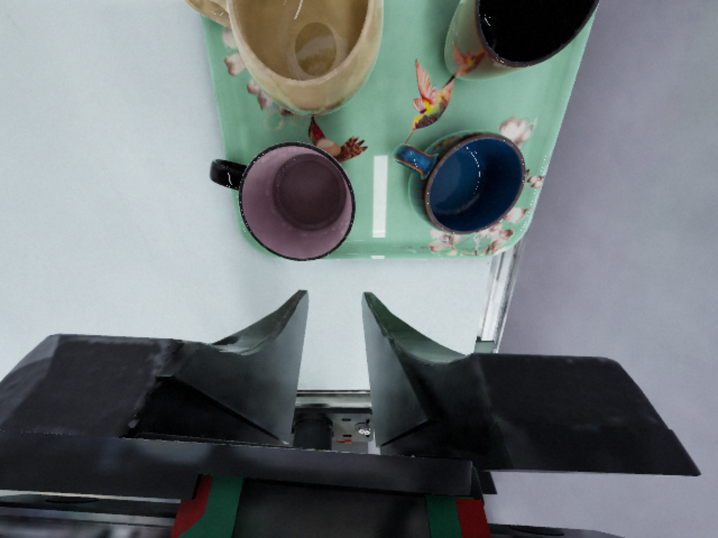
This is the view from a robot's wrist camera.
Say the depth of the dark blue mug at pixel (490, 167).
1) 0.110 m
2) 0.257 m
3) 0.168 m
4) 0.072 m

2) 0.257 m

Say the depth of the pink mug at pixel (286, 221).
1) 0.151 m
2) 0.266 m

2) 0.266 m

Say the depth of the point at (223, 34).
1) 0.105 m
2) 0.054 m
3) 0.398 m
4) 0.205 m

4) 0.205 m

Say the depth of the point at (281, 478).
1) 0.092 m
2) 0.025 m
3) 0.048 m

2) 0.025 m

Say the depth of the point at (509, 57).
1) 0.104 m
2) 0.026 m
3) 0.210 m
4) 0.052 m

3) 0.210 m

